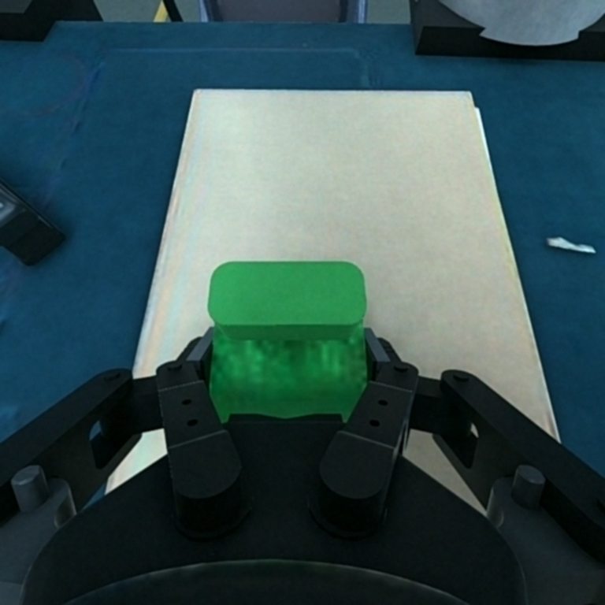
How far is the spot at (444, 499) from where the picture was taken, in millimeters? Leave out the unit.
63
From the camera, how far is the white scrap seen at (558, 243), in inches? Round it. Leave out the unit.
8
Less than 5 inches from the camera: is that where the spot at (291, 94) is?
No
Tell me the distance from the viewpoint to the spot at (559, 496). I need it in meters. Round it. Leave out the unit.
0.06
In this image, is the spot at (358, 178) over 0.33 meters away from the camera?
No
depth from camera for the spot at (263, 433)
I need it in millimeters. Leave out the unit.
80
